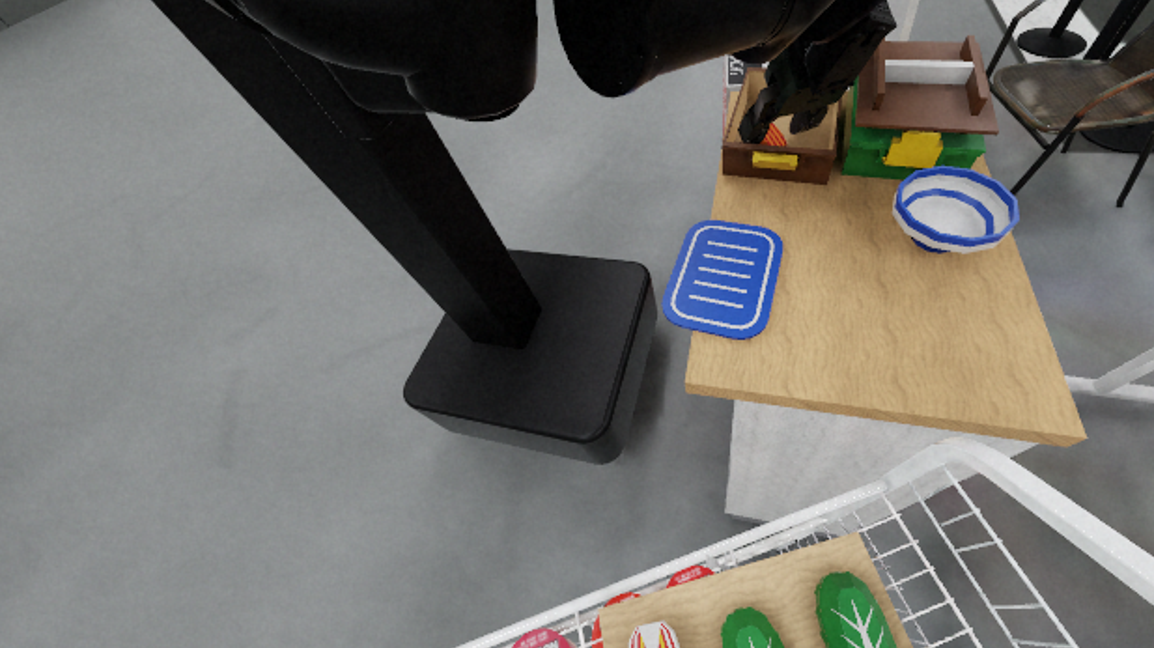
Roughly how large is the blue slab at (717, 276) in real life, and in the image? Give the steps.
True span ≈ 12.5 cm
Opposite edges: (674, 267), (774, 288)
Span in pixels = sqrt((774 - 674)^2 + (288 - 267)^2) = 102 px
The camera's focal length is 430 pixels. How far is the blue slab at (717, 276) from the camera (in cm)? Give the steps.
Distance = focal length * true span / span in pixels = 430 * 12.5 / 102 = 52.7 cm
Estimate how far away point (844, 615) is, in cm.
34.1
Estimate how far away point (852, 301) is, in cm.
49.1
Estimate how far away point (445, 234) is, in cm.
86.2
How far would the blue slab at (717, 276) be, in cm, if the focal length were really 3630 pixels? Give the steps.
Distance = focal length * true span / span in pixels = 3630 * 12.5 / 102 = 444.9 cm
